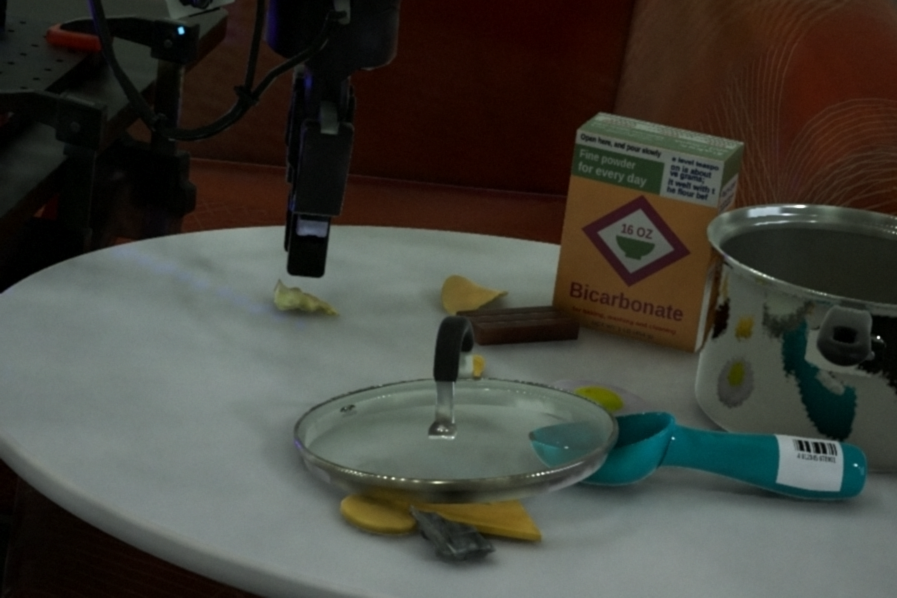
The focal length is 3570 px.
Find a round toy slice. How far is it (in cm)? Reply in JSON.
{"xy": [388, 520], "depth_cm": 176.4}
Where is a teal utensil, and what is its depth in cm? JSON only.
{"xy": [774, 455], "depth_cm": 187.0}
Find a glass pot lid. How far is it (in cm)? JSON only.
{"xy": [481, 446], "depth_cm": 179.3}
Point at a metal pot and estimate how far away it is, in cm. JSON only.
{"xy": [802, 291], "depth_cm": 191.1}
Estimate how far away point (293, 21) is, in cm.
199.3
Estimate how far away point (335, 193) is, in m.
2.00
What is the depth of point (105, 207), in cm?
242.9
